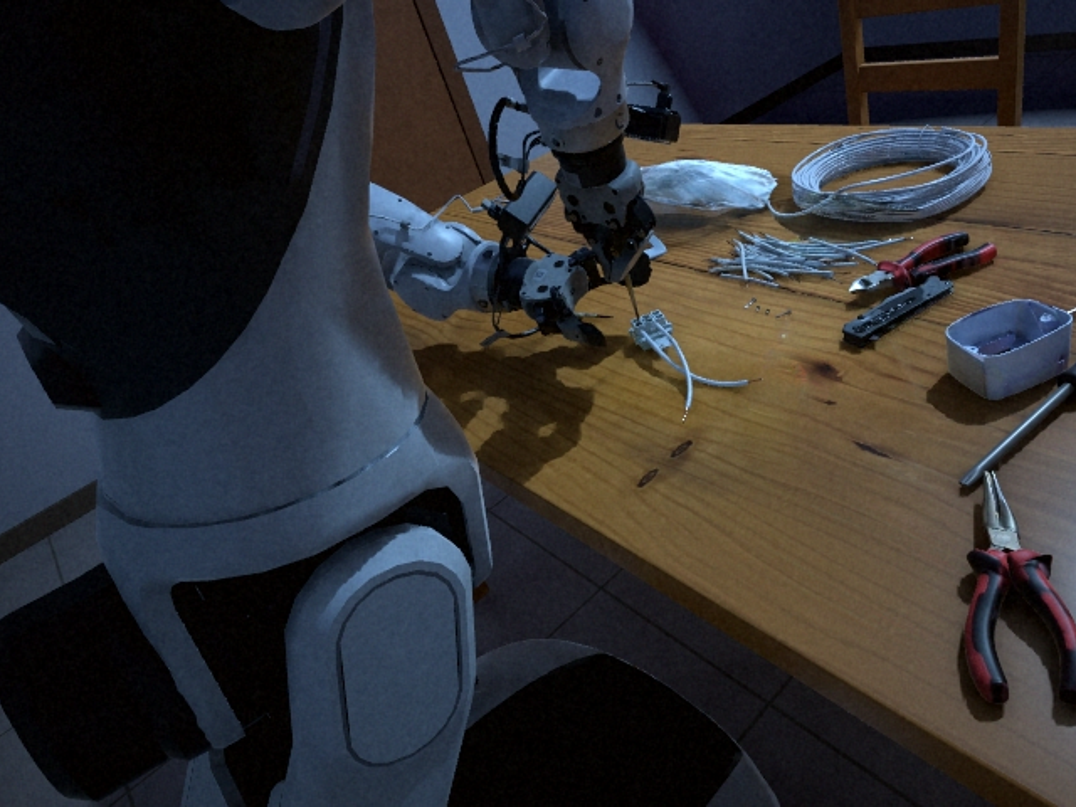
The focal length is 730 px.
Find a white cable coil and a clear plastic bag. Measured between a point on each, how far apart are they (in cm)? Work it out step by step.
White cable coil: at (875, 152), depth ≈ 104.2 cm
Clear plastic bag: at (686, 179), depth ≈ 98.8 cm
Gap across the image ≈ 27.7 cm
Depth gap = 104.2 - 98.8 = 5.4 cm
Distance = √(gap across the image² + depth gap²) = √(27.7² + 5.4²) = 28.2 cm
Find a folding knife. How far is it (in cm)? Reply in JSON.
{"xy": [891, 306], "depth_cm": 72.2}
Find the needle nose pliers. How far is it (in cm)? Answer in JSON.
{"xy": [982, 659], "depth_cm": 40.4}
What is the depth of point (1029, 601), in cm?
42.8
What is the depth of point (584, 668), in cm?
103.2
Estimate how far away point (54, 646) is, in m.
0.455
